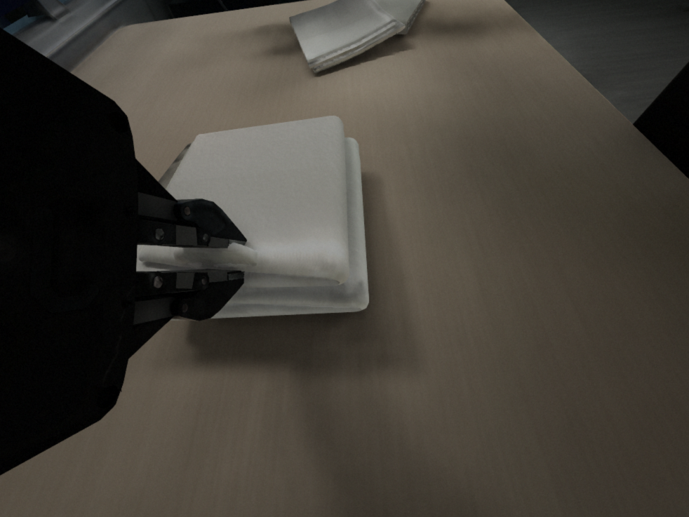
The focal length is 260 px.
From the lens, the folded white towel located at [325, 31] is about 444 mm away.
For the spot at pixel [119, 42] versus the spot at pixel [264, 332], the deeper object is the spot at pixel [119, 42].
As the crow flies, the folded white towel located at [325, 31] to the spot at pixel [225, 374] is 542 mm.
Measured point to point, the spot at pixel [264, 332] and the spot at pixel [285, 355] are 26 mm apart.
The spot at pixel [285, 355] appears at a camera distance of 197 mm.
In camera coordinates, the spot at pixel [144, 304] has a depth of 95 mm.
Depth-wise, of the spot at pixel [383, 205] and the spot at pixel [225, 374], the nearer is the spot at pixel [225, 374].
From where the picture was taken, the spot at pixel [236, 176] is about 201 mm away.
